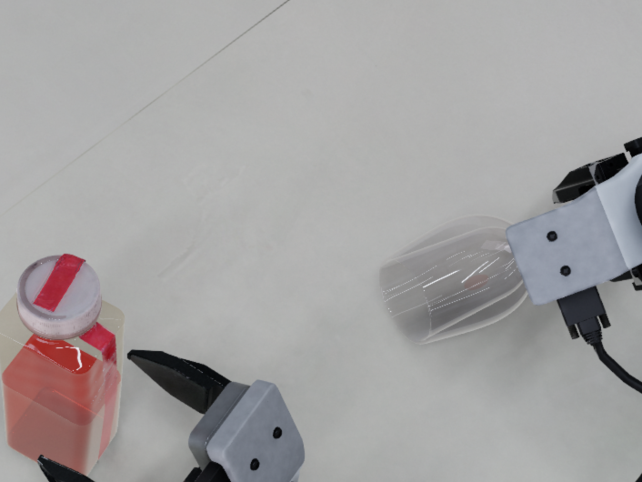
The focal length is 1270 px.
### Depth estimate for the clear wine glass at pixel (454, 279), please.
Around 75cm

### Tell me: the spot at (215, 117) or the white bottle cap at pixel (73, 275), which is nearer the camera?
The white bottle cap at pixel (73, 275)

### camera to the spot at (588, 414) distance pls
Around 79cm

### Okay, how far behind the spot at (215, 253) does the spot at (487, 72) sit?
Around 12cm

